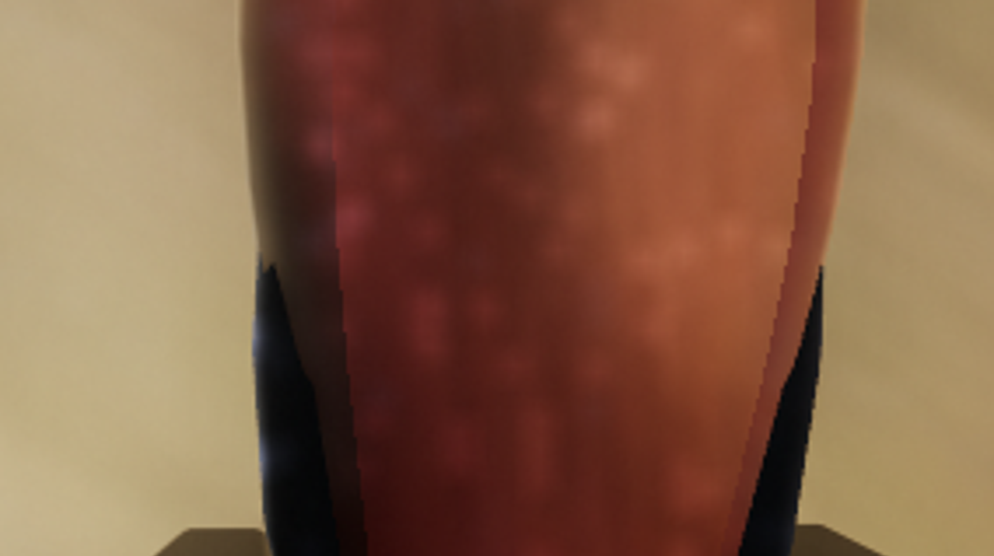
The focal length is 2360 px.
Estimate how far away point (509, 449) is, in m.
0.09
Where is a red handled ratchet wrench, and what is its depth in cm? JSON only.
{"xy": [579, 257], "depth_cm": 8.3}
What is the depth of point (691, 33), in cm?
8.0
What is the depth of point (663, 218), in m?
0.08
